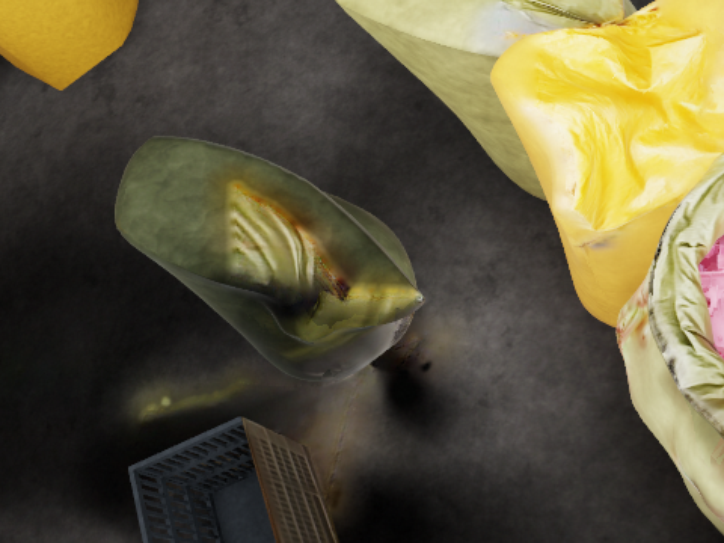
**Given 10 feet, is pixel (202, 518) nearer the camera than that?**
yes

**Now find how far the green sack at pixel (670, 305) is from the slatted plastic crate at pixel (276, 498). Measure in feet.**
~2.7 feet

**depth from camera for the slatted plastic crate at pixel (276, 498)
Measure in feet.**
~5.4 feet

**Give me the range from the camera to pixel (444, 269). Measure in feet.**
~6.6 feet

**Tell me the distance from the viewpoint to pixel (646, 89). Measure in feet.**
~4.0 feet

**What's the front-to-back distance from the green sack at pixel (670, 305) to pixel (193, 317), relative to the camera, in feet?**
~3.5 feet

